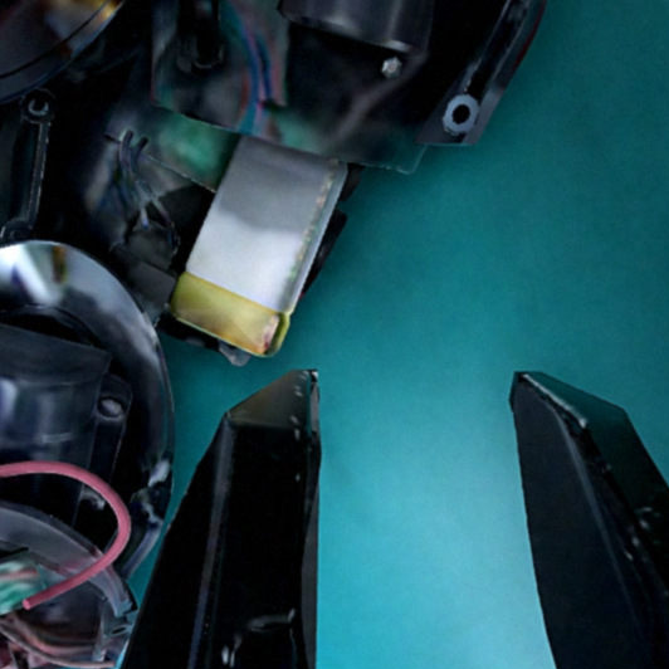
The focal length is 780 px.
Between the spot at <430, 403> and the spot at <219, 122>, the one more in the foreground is the spot at <219, 122>.
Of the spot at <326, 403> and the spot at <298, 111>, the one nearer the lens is the spot at <298, 111>.
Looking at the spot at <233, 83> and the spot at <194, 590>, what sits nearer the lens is the spot at <194, 590>.
